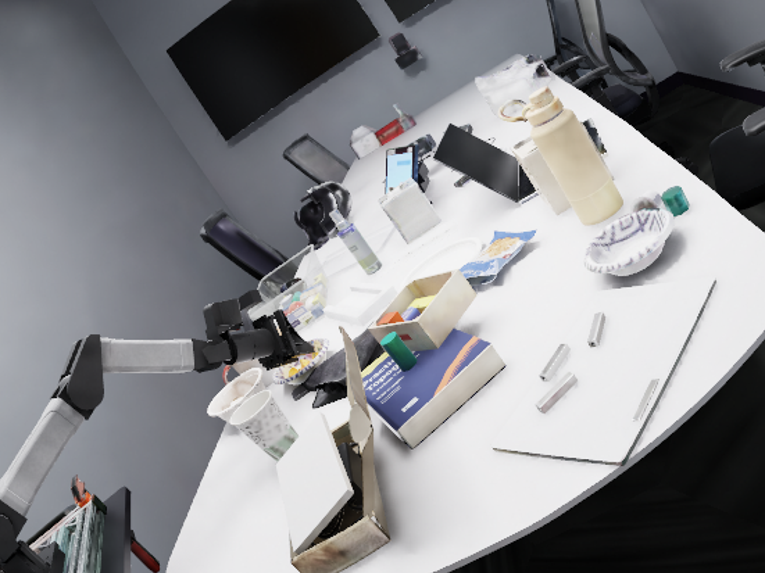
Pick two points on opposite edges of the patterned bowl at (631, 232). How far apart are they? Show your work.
Physical span ≈ 15.2 cm
Opposite edges: (587, 269), (674, 217)
Span in pixels = √((674 − 587)² + (269 − 217)²) = 101 px
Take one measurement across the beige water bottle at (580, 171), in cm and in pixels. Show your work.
Physical span ≈ 25.3 cm
Opposite edges: (528, 104), (614, 214)
Span in pixels = √((614 − 528)² + (214 − 104)²) = 140 px
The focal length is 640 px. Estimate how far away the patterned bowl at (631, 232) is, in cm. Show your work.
Depth = focal length × physical span / span in pixels = 640 × 15.2 / 101 = 96.3 cm
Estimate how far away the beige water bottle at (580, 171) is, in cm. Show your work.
Depth = focal length × physical span / span in pixels = 640 × 25.3 / 140 = 115.7 cm
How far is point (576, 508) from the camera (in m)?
1.57
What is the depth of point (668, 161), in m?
1.21
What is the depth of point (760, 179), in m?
1.58
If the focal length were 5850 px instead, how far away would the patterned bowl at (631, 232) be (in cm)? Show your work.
Depth = focal length × physical span / span in pixels = 5850 × 15.2 / 101 = 880.4 cm
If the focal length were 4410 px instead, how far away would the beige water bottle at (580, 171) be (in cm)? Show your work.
Depth = focal length × physical span / span in pixels = 4410 × 25.3 / 140 = 797.0 cm
